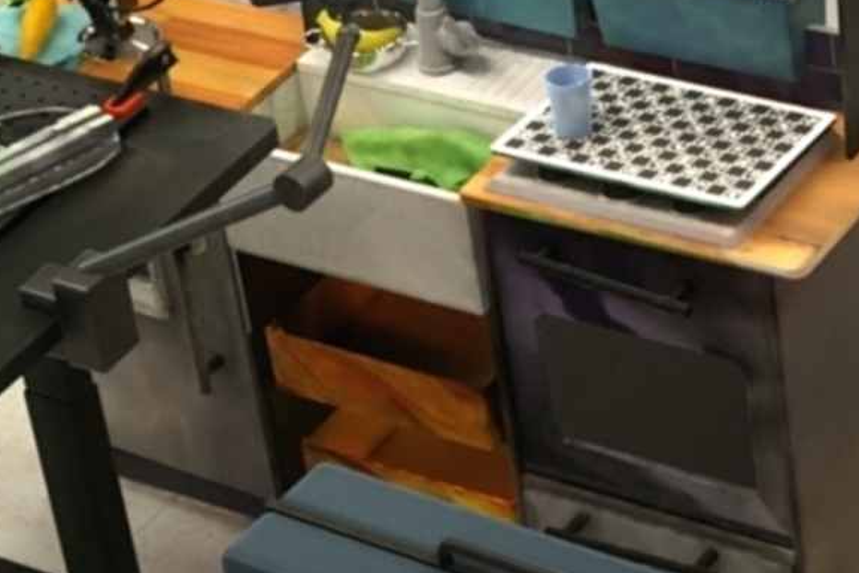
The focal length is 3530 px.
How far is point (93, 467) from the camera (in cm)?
385.7
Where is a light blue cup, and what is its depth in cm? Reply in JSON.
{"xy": [577, 85], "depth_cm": 361.0}
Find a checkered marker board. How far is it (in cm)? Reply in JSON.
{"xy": [755, 135], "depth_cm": 360.8}
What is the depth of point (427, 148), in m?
3.858
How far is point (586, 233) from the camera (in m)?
3.635
